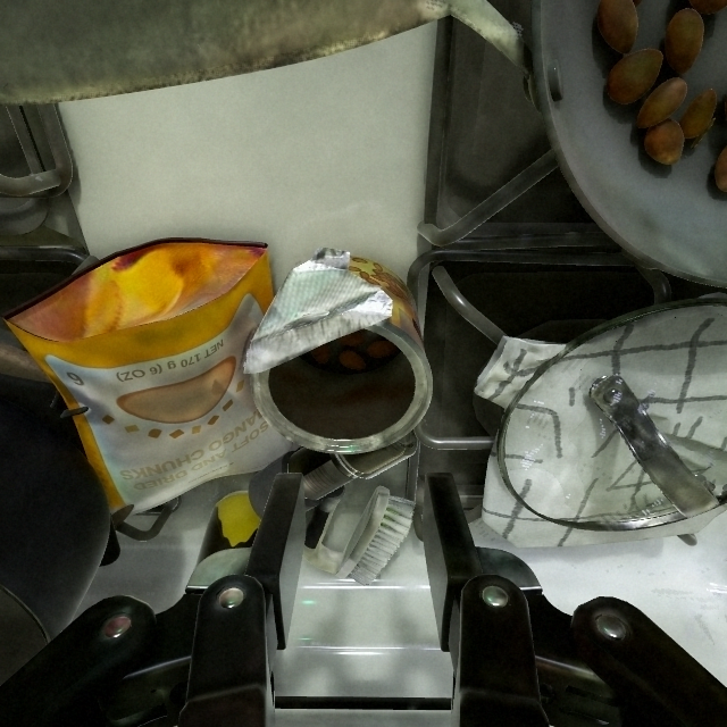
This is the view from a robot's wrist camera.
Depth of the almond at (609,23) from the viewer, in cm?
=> about 16.0 cm
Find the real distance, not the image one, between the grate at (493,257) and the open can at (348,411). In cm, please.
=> about 11.5 cm
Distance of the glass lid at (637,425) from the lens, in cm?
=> about 23.6 cm
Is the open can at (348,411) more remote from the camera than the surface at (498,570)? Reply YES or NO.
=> YES
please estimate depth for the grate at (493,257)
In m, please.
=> about 0.257 m
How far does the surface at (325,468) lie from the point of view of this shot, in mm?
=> about 305 mm
